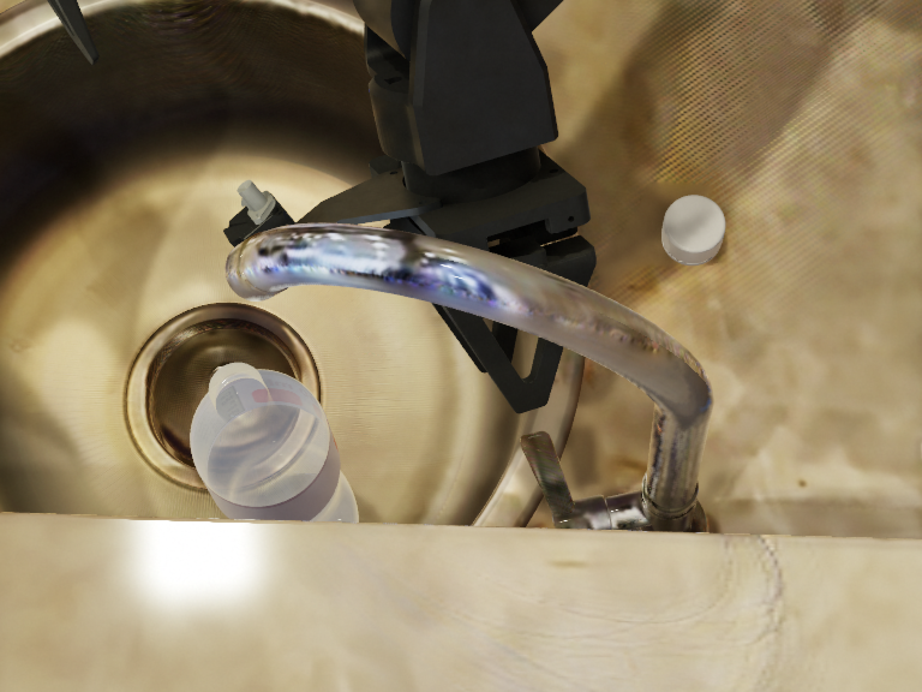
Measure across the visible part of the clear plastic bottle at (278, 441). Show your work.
Physical span ≈ 7.3 cm
Edges: (189, 439), (335, 443)
Span in pixels = √((335 − 189)² + (443 − 439)²) = 146 px
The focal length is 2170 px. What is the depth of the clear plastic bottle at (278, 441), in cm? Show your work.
Depth = focal length × physical span ÷ span in pixels = 2170 × 7.3 ÷ 146 = 108.5 cm
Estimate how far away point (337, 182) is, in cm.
126.8
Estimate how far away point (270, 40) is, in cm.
118.5
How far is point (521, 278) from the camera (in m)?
0.745
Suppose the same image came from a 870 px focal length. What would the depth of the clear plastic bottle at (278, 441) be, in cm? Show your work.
Depth = focal length × physical span ÷ span in pixels = 870 × 7.3 ÷ 146 = 43.5 cm
